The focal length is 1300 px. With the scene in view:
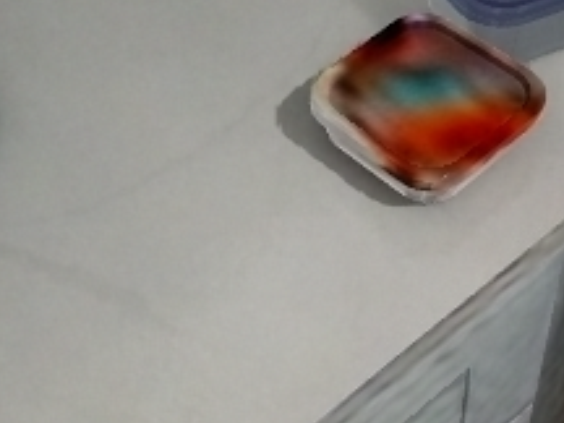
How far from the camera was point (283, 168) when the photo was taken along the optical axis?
0.769 meters

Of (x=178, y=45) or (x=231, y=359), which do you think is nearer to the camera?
(x=231, y=359)

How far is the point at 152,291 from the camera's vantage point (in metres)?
0.718

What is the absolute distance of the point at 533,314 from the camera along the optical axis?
83.7 centimetres

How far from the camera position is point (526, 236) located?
734mm

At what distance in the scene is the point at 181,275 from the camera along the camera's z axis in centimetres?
72.4

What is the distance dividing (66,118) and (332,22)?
7.19 inches

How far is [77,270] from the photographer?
728 mm

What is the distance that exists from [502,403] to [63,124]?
1.129 ft

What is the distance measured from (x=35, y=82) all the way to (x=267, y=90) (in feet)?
0.488

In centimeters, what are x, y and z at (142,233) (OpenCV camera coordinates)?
(-7.9, 1.3, 74.3)

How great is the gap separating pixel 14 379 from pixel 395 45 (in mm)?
296

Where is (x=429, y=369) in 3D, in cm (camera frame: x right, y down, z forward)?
(8.2, 8.9, 76.8)

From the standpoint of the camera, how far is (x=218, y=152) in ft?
2.553

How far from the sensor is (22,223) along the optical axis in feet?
2.461
